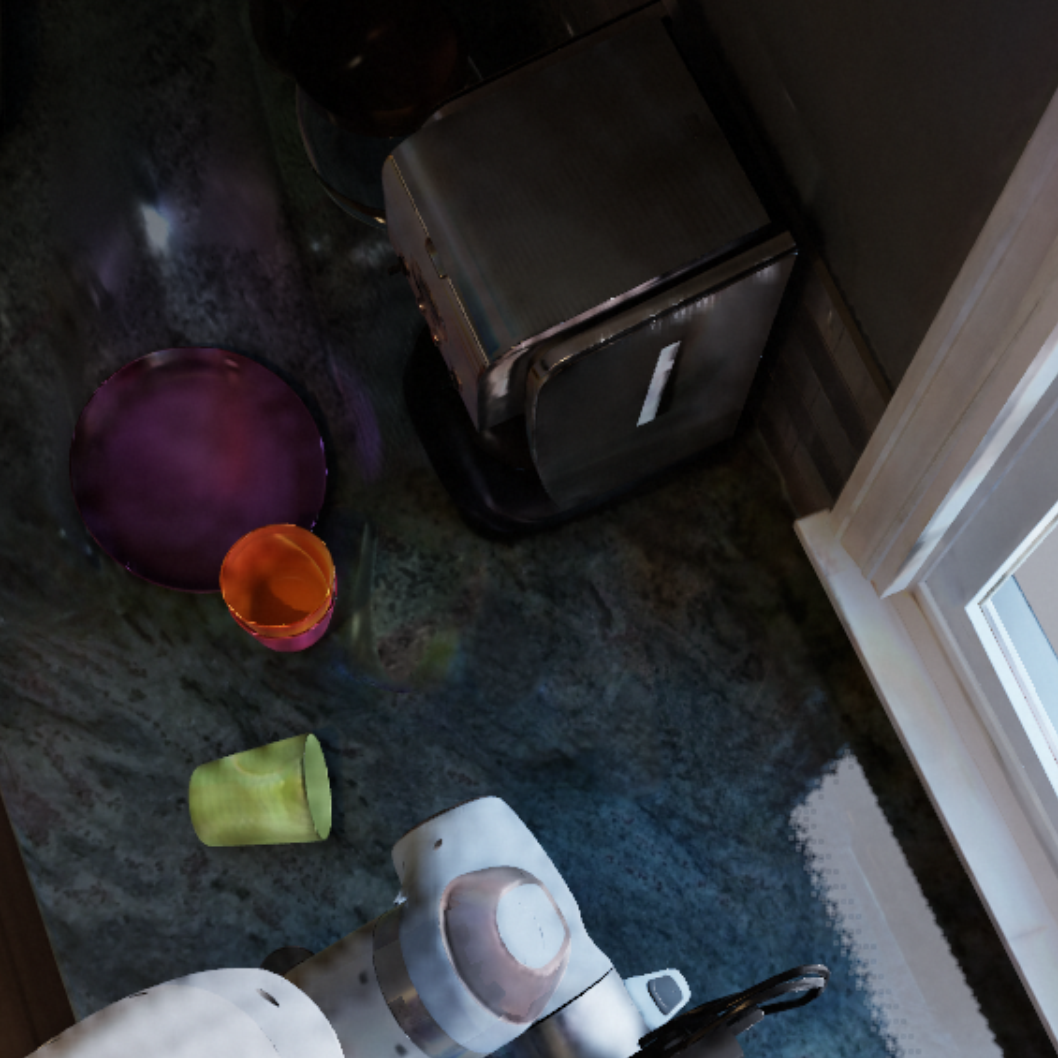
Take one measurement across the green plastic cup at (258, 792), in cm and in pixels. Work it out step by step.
Actual size ≈ 6.6 cm
Edge pixels: (253, 749), (265, 844)
Size in pixels = √((265 - 253)² + (844 - 749)²) = 96 px
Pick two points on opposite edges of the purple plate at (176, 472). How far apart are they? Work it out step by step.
Actual size ≈ 18.6 cm
Edge pixels: (90, 531), (297, 396)
Size in pixels = √((297 - 90)² + (531 - 396)²) = 247 px
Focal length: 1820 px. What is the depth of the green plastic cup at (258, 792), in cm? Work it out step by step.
Depth = focal length × actual size / size in pixels = 1820 × 6.6 / 96 = 125.1 cm
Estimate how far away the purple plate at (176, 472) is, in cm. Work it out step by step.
Depth = focal length × actual size / size in pixels = 1820 × 18.6 / 247 = 137.1 cm
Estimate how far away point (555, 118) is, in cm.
113.0
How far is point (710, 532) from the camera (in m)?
1.425
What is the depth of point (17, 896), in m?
2.166
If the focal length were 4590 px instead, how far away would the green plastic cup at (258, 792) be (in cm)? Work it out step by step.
Depth = focal length × actual size / size in pixels = 4590 × 6.6 / 96 = 315.6 cm
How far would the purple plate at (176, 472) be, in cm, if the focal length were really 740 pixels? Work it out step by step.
Depth = focal length × actual size / size in pixels = 740 × 18.6 / 247 = 55.7 cm
